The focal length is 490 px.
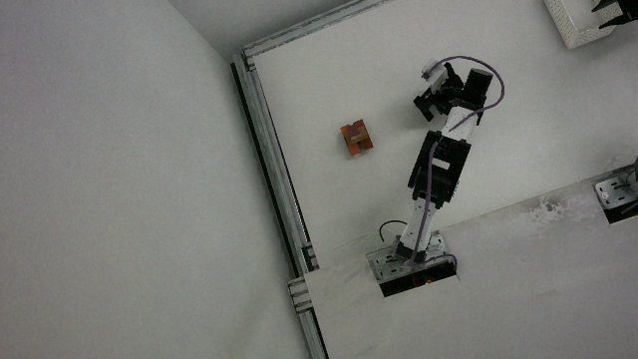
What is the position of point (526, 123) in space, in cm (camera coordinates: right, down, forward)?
(57.5, -15.6, 136.7)

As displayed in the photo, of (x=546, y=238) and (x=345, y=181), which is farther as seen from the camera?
(x=345, y=181)

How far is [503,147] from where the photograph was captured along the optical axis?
136.9cm

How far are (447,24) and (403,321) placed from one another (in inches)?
34.09

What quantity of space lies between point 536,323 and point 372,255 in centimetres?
45.7

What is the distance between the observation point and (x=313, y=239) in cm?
143.1

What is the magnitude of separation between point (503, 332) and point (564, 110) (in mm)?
622

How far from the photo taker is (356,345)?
1352mm

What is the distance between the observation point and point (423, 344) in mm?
1318

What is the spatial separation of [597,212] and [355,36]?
84.0cm

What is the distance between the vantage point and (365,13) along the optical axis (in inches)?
59.90

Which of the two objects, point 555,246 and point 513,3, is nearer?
point 555,246

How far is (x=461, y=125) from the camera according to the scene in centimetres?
105.9

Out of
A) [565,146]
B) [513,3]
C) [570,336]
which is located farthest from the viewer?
[513,3]

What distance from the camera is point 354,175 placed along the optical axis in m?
1.440

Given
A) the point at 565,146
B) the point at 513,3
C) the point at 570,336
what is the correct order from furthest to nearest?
the point at 513,3 → the point at 565,146 → the point at 570,336

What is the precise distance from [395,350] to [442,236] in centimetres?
33.1

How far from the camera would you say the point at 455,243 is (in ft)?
4.417

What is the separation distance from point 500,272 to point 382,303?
32.6cm

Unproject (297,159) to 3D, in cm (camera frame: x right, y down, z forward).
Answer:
(-6.4, -6.1, 148.4)

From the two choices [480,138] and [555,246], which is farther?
[480,138]

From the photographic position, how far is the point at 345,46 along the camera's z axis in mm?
1516

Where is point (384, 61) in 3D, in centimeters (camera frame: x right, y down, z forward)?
(19.6, -35.4, 148.2)
